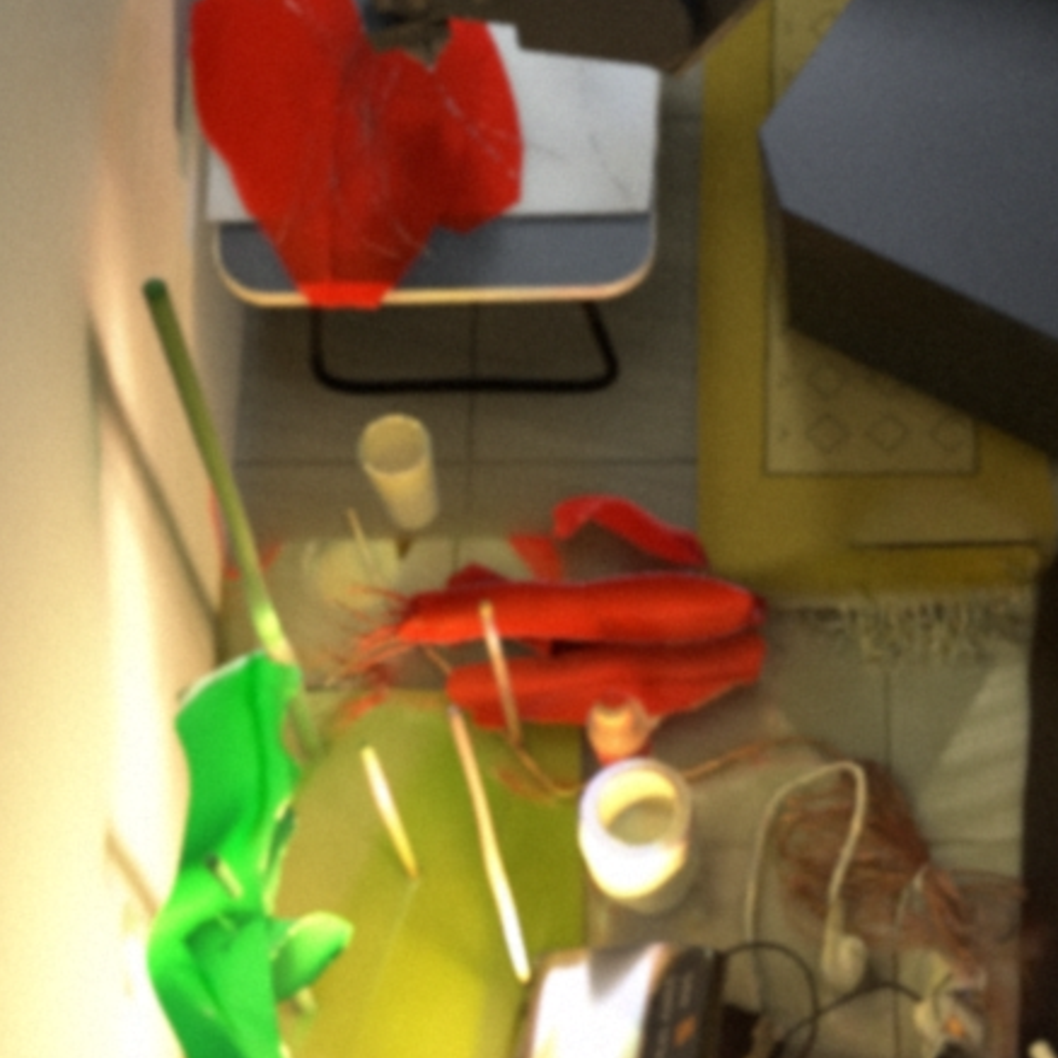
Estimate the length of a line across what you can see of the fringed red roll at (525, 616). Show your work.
Actual size ≈ 36.8 cm
Opposite edges: (358, 635), (752, 591)
Size in the image = √((752 - 358)² + (635 - 591)²) = 396 px
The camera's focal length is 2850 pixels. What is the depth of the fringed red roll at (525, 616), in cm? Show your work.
Distance = focal length × actual size / size in the image = 2850 × 36.8 / 396 = 264.8 cm
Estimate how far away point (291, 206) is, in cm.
256.9
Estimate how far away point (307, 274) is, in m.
2.540
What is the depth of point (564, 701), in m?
2.611
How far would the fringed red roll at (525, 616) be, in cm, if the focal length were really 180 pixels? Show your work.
Distance = focal length × actual size / size in the image = 180 × 36.8 / 396 = 16.7 cm
